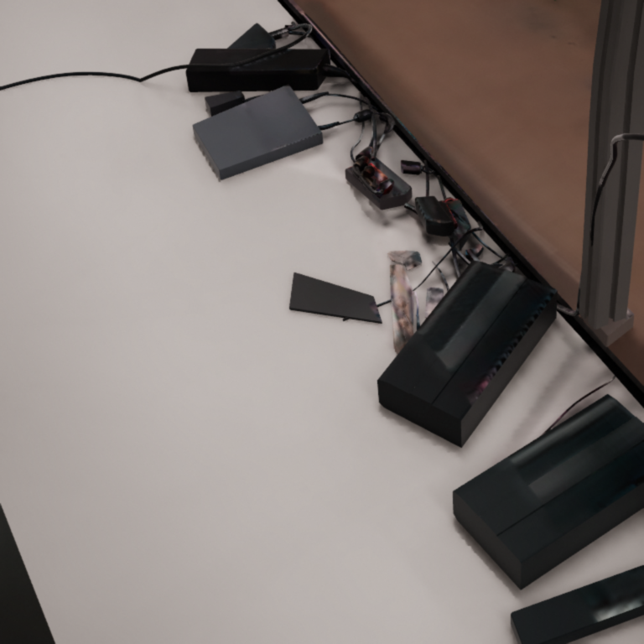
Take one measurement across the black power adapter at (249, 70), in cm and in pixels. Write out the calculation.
True size ≈ 21.8 cm
Endpoints: (185, 71), (321, 69)
Apparent size = √((321 - 185)² + (71 - 69)²) = 136 px
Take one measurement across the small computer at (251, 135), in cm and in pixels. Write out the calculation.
True size ≈ 17.6 cm
Endpoints: (206, 155), (308, 112)
Apparent size = √((308 - 206)² + (155 - 112)²) = 111 px
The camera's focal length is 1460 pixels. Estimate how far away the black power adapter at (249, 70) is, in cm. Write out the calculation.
Depth = focal length × true size / apparent size = 1460 × 21.8 / 136 = 234.0 cm
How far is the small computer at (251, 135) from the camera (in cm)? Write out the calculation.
Depth = focal length × true size / apparent size = 1460 × 17.6 / 111 = 231.5 cm
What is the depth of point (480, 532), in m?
1.621
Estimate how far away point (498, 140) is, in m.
2.168
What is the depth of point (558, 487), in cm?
162.6
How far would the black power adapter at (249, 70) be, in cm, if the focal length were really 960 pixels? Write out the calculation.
Depth = focal length × true size / apparent size = 960 × 21.8 / 136 = 153.9 cm
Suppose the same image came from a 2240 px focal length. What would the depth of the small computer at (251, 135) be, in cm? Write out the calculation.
Depth = focal length × true size / apparent size = 2240 × 17.6 / 111 = 355.2 cm
